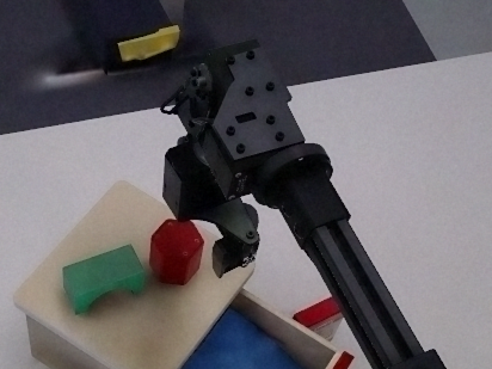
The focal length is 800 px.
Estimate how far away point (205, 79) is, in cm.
46.0
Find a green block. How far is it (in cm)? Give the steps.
Pixel: (85, 277)
Opposite edges: (65, 292), (140, 264)
Span in pixels = sqrt((140 - 65)^2 + (292 - 264)^2) = 80 px
True span ≈ 6.5 cm
Depth = focal length * true span / span in pixels = 800 * 6.5 / 80 = 65.0 cm
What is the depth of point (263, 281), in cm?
80.3
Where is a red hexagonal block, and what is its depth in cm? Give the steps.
Pixel: (176, 253)
Opposite edges: (150, 249), (201, 255)
Span in pixels = sqrt((201 - 150)^2 + (255 - 249)^2) = 51 px
True span ≈ 4.2 cm
Depth = focal length * true span / span in pixels = 800 * 4.2 / 51 = 65.9 cm
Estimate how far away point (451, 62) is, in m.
1.01
